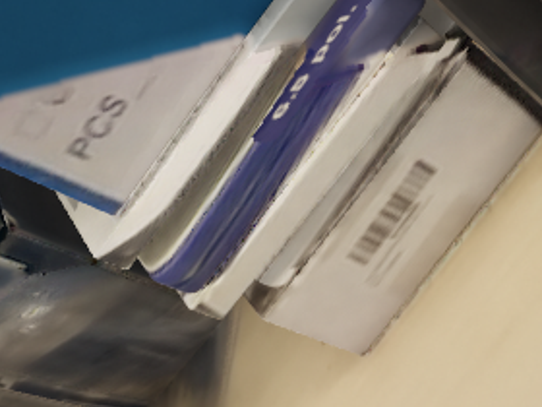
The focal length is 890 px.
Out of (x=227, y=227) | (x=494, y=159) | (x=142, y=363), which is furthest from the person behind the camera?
(x=142, y=363)

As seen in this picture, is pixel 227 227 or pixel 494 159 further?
pixel 494 159

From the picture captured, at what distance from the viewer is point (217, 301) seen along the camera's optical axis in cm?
26.4

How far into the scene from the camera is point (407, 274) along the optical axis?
29.3 centimetres

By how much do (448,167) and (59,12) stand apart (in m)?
0.124

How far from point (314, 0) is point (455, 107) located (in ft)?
0.187

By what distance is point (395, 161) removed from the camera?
26.4cm

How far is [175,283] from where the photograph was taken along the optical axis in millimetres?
253

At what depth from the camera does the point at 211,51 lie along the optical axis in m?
0.236

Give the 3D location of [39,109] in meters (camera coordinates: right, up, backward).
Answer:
(-0.055, 0.022, -0.223)

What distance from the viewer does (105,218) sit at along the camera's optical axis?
0.253 meters

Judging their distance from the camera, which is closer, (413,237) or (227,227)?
(227,227)

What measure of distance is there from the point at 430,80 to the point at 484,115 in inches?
1.01

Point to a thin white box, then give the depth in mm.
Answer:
(337, 148), 252 mm

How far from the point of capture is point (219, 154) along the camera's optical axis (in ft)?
0.815

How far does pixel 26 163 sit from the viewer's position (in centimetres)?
22.9

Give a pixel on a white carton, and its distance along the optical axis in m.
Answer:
(409,202), 0.276 m

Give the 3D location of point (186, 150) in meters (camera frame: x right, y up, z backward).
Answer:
(-0.022, 0.014, -0.244)

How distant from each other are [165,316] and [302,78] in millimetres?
146

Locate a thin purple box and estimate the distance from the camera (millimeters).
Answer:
(217, 208), 245 millimeters
